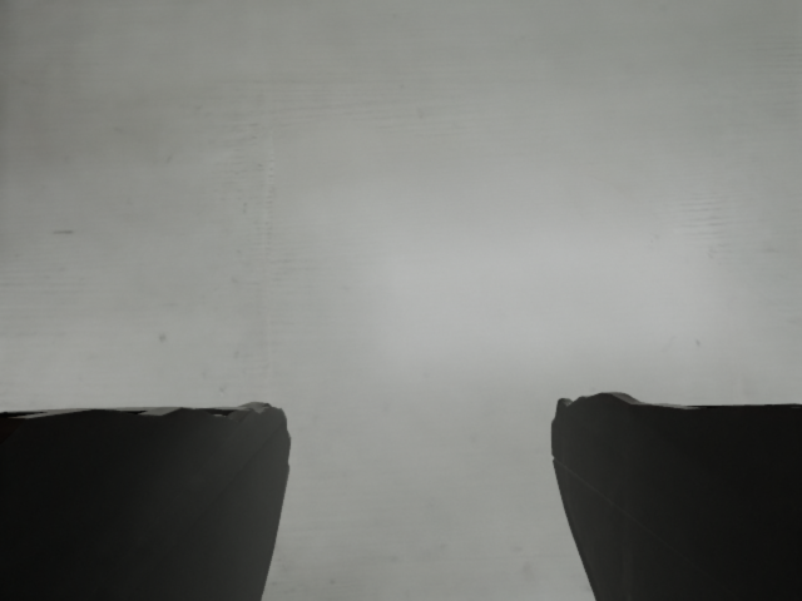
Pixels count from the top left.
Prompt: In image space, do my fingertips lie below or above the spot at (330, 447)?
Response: Above.

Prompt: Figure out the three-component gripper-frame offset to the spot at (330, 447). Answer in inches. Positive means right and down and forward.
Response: (-1.5, +5.6, +5.0)

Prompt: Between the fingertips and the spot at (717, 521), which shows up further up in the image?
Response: The fingertips.

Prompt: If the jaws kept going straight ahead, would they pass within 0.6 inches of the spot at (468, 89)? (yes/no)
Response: No.

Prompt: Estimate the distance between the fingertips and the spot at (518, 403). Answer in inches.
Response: 7.8

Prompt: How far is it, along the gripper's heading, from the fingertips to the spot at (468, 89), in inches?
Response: 10.3

